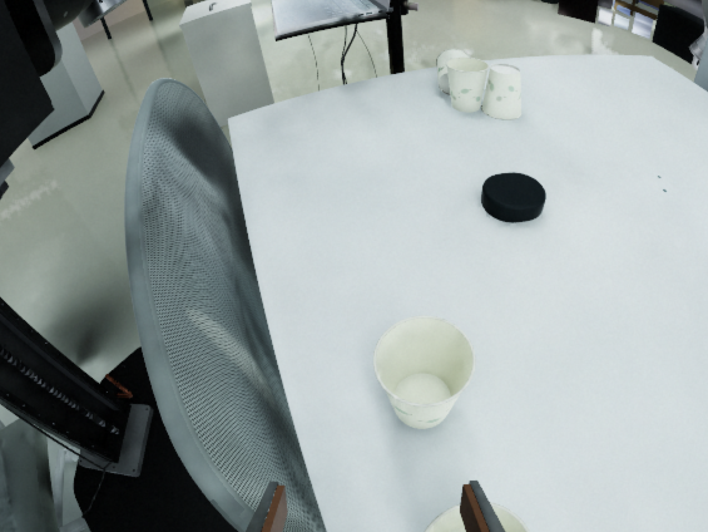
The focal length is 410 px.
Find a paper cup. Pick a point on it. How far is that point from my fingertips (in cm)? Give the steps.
Where the fingertips would meet: pixel (374, 500), depth ≈ 15.9 cm
Paper cup: pixel (429, 345), depth ≈ 33.4 cm
Forward = object depth − fingertip depth = 33.4 − 15.9 = 17.5 cm
Right of the fingertips ≈ 4.9 cm
Down from the fingertips ≈ -5.3 cm
Distance = √(forward² + right² + down²) = √(17.5² + 4.9² + (-5.3)²) = 18.9 cm
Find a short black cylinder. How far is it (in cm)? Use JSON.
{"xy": [501, 205], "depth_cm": 45.3}
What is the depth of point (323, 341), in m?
0.403
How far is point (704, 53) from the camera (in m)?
0.786
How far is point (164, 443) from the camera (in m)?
0.791
